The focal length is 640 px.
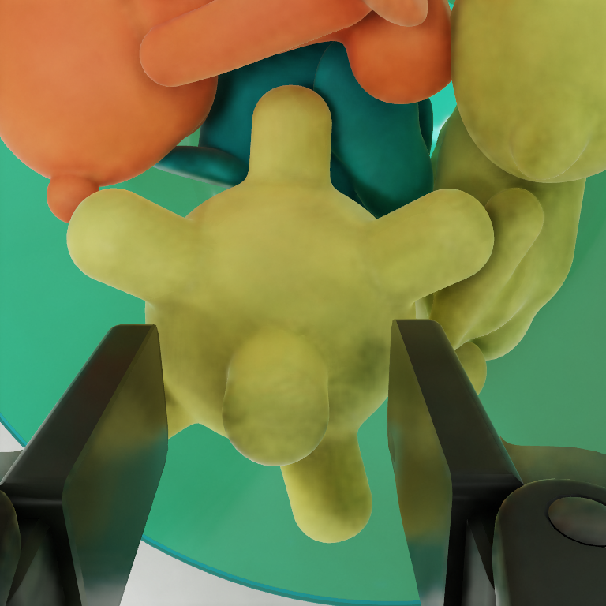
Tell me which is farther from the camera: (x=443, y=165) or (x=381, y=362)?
(x=443, y=165)

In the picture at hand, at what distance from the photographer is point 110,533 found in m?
0.065

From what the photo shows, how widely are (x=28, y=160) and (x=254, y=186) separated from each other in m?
0.041

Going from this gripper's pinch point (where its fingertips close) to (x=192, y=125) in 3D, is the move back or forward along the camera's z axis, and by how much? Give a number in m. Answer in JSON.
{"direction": "forward", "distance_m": 0.020}

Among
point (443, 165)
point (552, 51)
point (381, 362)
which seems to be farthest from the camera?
point (443, 165)

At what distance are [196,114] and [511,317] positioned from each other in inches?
2.56

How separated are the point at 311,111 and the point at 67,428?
66 mm

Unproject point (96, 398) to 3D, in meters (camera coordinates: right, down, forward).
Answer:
(-0.022, 0.010, 0.066)

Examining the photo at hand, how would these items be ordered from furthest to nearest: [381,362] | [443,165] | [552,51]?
[443,165] > [381,362] > [552,51]

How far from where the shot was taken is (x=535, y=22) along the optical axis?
7.8cm

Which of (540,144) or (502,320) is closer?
(540,144)

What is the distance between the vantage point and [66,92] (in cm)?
9.9

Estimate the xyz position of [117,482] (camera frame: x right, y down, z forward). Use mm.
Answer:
(-20, 19, 68)

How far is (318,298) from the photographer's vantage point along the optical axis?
3.59 inches

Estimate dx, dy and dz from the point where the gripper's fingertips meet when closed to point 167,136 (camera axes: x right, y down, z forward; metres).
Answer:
(-0.020, -0.041, 0.017)

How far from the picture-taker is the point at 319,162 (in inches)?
4.18

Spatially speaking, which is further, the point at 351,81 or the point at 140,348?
the point at 351,81

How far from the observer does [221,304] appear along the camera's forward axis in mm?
92

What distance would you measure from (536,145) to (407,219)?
20mm

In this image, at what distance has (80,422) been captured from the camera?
62 millimetres

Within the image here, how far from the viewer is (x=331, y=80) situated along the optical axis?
0.111 m

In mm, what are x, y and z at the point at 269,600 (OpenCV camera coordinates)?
(-11, 101, 216)

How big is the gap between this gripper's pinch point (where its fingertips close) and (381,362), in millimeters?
17

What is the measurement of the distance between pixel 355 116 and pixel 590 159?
0.042 m

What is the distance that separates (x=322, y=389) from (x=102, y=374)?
27 millimetres

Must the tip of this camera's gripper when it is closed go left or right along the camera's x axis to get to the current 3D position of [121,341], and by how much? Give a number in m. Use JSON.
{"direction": "left", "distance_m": 0.019}

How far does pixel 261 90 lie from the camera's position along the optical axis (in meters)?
0.118
